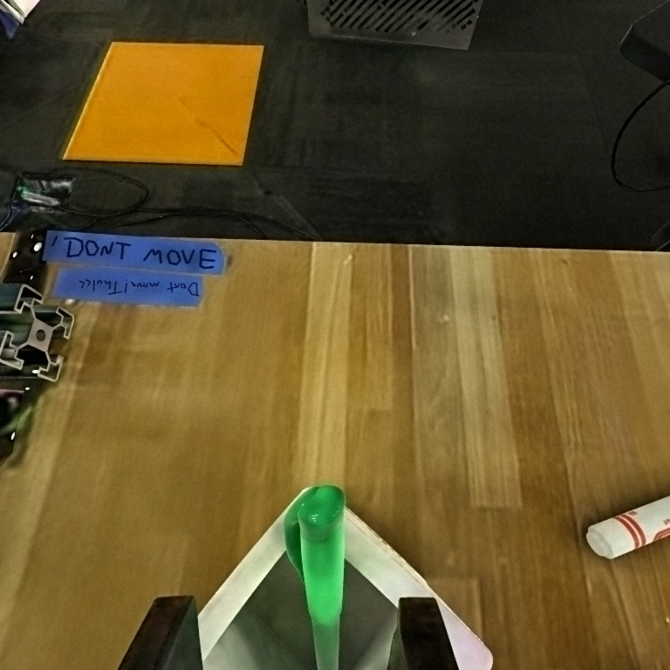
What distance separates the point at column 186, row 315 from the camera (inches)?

9.6

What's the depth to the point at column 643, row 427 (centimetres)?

21.6

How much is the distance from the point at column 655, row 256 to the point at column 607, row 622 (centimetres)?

22.1

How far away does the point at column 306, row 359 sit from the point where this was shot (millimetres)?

232

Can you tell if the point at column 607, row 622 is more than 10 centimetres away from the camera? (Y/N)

Y

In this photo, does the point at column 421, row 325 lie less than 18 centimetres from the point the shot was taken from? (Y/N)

N

